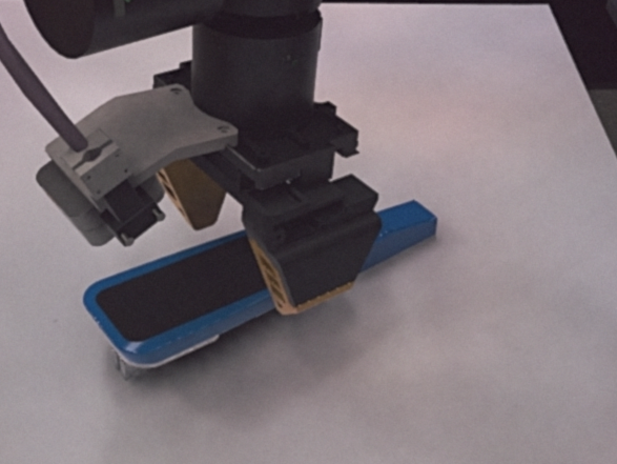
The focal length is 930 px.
Camera distance of the spot at pixel (536, 17) (cm)? The depth of the spot at pixel (536, 17) is 80.4 centimeters.
What distance separates the spot at pixel (159, 449) from the spot at pixel (398, 374) (cm)? The spot at pixel (159, 449) and the spot at pixel (398, 374) sit about 12.9 centimeters from each other.
Answer this for the image: the spot at pixel (37, 376) closer to the camera than the spot at pixel (21, 20)? Yes.
